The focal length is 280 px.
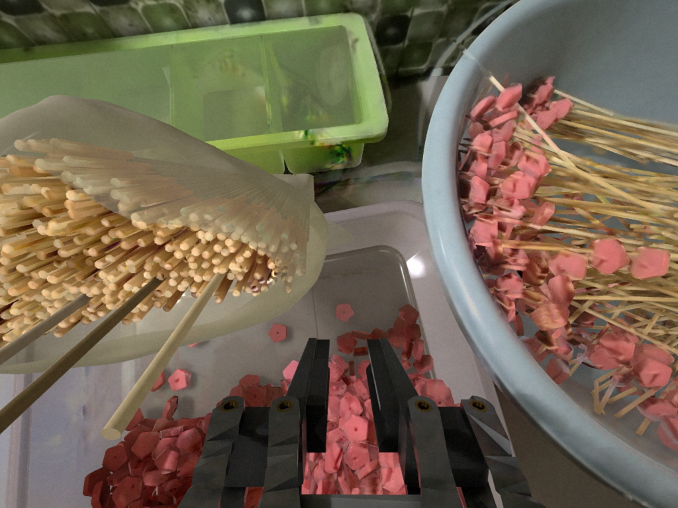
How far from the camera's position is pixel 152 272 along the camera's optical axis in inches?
3.22

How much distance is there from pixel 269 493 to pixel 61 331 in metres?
0.077

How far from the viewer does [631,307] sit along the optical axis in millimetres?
160

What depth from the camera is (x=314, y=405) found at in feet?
0.352

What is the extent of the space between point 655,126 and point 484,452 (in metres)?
0.361

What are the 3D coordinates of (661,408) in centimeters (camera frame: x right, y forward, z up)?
(18.6, 15.9, -8.9)

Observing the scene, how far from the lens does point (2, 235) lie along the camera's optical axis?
0.065 m

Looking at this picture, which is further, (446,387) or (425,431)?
(446,387)

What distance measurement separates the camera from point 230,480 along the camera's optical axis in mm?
98

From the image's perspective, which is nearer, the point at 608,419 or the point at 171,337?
the point at 171,337

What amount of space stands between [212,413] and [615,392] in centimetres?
27.7

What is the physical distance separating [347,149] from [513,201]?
0.138 metres

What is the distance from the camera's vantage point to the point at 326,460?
0.178 m

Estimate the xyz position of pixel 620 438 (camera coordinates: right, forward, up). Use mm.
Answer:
(133, 130, -87)

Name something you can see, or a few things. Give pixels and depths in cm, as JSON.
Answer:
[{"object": "wooden stick", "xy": [87, 344], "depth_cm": 5.7}]

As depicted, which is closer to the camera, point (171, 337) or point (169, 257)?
point (171, 337)

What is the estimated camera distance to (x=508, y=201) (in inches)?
6.02

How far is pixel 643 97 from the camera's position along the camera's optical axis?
25.4 cm
